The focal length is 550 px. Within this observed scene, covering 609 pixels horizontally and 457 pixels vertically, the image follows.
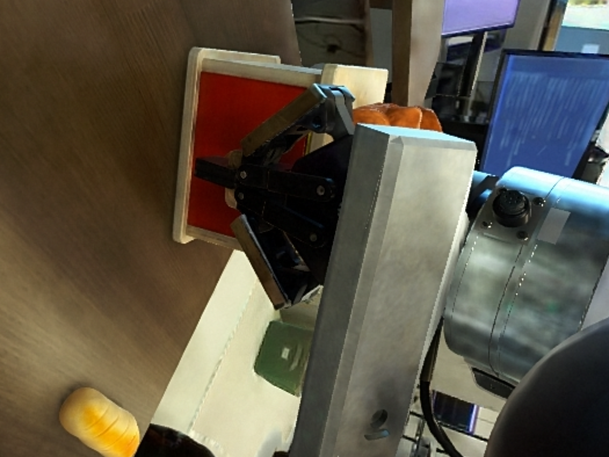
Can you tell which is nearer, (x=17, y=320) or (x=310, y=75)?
(x=17, y=320)

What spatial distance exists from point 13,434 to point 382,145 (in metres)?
0.276

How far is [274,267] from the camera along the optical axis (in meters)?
0.314

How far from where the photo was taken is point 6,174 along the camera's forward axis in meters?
0.254

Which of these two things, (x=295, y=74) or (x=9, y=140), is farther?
(x=295, y=74)

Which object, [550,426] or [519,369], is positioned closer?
[550,426]

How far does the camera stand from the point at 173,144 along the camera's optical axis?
38.9cm

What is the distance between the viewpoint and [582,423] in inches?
4.03

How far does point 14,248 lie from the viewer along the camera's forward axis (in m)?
0.271

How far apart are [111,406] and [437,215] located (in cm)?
27.6

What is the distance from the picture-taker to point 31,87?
0.256 m

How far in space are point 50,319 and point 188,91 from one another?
0.181m

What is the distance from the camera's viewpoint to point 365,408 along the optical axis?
0.198 m

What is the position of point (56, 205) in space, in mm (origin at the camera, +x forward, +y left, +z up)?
(292, 137, 12)

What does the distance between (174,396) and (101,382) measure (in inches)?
73.91

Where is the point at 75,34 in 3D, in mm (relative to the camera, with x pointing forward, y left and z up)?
(274, 119, 102)

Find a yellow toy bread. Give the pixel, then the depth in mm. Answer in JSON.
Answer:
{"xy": [75, 415], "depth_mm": 332}

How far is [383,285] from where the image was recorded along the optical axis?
18.1 cm
